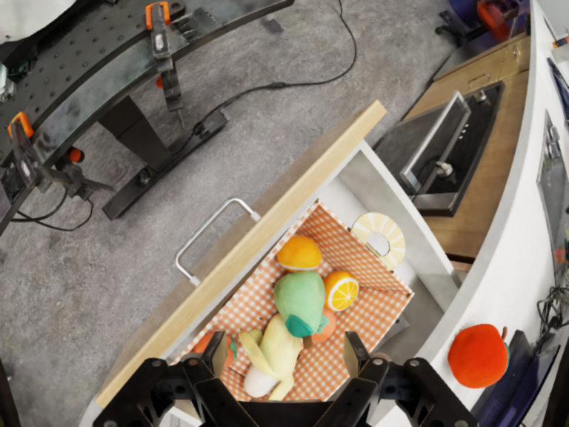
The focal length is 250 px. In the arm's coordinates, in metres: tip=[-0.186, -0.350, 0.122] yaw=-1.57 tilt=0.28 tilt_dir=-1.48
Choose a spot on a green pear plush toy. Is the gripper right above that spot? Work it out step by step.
Green pear plush toy: pixel (300, 304)
Where the gripper would land: (250, 280)
Gap right in the image ≈ 0.048 m
Gap up in the image ≈ -0.016 m
Image right, in the arm's axes = (cos(yaw), sin(yaw)) = (cos(-1.57), sin(-1.57)) = (0.001, -1.000)
Image up, in the arm's axes = (-sin(yaw), cos(yaw)) = (1.000, 0.001)
Move = gap right · image right + gap up · image up = 0.048 · (0.001, -1.000) + (-0.016) · (1.000, 0.001) = (-0.016, -0.048) m
Goal = tip + move = (-0.186, -0.350) + (-0.016, -0.048) = (-0.202, -0.398) m
Distance to move = √((-0.016)² + (-0.048)²) = 0.051 m
Lined up (within 0.02 m)? 0.051 ≥ 0.02, so no
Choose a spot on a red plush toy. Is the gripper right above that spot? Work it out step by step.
Red plush toy: pixel (475, 368)
Where the gripper would land: (250, 280)
Gap right in the image ≈ 0.212 m
Gap up in the image ≈ -0.086 m
Image right, in the arm's axes = (cos(yaw), sin(yaw)) = (cos(-1.57), sin(-1.57)) = (0.001, -1.000)
Image up, in the arm's axes = (-sin(yaw), cos(yaw)) = (1.000, 0.001)
Move = gap right · image right + gap up · image up = 0.212 · (0.001, -1.000) + (-0.086) · (1.000, 0.001) = (-0.086, -0.212) m
Goal = tip + move = (-0.186, -0.350) + (-0.086, -0.212) = (-0.272, -0.562) m
Distance to move = √((-0.086)² + (-0.212)²) = 0.229 m
Lined up (within 0.02 m)? 0.229 ≥ 0.02, so no
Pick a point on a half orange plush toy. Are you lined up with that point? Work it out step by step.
Half orange plush toy: pixel (340, 284)
Where the gripper would land: (250, 280)
Gap right in the image ≈ 0.110 m
Gap up in the image ≈ -0.004 m
Image right, in the arm's axes = (cos(yaw), sin(yaw)) = (cos(-1.57), sin(-1.57)) = (0.001, -1.000)
Image up, in the arm's axes = (-sin(yaw), cos(yaw)) = (1.000, 0.001)
Move = gap right · image right + gap up · image up = 0.110 · (0.001, -1.000) + (-0.004) · (1.000, 0.001) = (-0.004, -0.110) m
Goal = tip + move = (-0.186, -0.350) + (-0.004, -0.110) = (-0.190, -0.460) m
Distance to move = √((-0.004)² + (-0.110)²) = 0.110 m
Lined up (within 0.02 m)? 0.110 ≥ 0.02, so no
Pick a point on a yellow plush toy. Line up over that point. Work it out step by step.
Yellow plush toy: pixel (276, 358)
Where the gripper would land: (250, 280)
Gap right in the image ≈ 0.023 m
Gap up in the image ≈ -0.092 m
Image right, in the arm's axes = (cos(yaw), sin(yaw)) = (cos(-1.57), sin(-1.57)) = (0.001, -1.000)
Image up, in the arm's axes = (-sin(yaw), cos(yaw)) = (1.000, 0.001)
Move = gap right · image right + gap up · image up = 0.023 · (0.001, -1.000) + (-0.092) · (1.000, 0.001) = (-0.092, -0.023) m
Goal = tip + move = (-0.186, -0.350) + (-0.092, -0.023) = (-0.278, -0.373) m
Distance to move = √((-0.092)² + (-0.023)²) = 0.095 m
Already lined up (within 0.02 m)? 0.095 ≥ 0.02, so no
